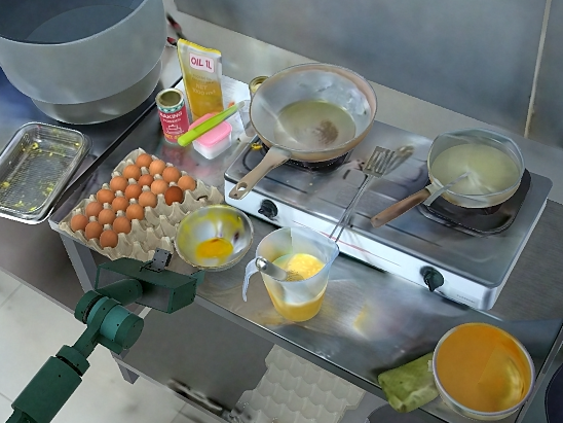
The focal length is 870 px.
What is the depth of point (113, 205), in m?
2.16
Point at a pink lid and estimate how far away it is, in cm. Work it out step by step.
Pixel: (214, 136)
Edge pixels: (200, 144), (231, 125)
Size in pixels = sqrt((231 - 200)^2 + (144 - 125)^2) = 36 px
True size ≈ 9.9 cm
Depth = focal length * true size / size in pixels = 870 * 9.9 / 36 = 239.2 cm
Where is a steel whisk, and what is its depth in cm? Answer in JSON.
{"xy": [279, 274], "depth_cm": 181.3}
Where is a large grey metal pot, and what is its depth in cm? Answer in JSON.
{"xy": [67, 14], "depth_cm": 256.1}
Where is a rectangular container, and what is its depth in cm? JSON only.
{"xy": [33, 150], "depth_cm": 236.7}
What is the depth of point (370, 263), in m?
1.98
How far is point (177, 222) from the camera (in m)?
2.16
